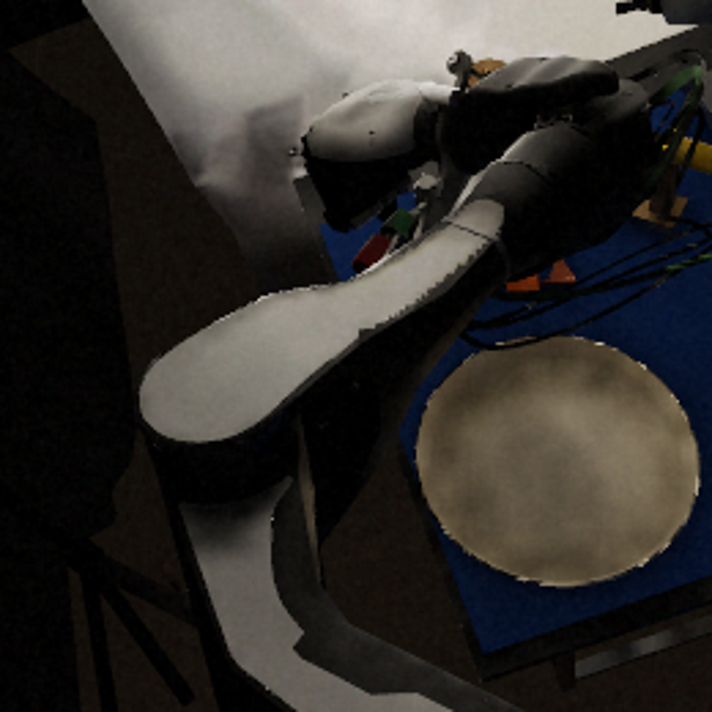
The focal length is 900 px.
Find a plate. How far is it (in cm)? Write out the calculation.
Pixel: (595, 494)
Endpoints: (421, 491), (695, 435)
Apparent span = √((695 - 421)² + (491 - 435)²) = 280 px
Real span ≈ 19.9 cm
Depth = focal length · real span / apparent span = 900 · 19.9 / 280 = 64.0 cm
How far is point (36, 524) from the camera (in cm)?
121.4
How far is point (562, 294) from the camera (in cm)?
47.1
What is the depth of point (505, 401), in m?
0.711
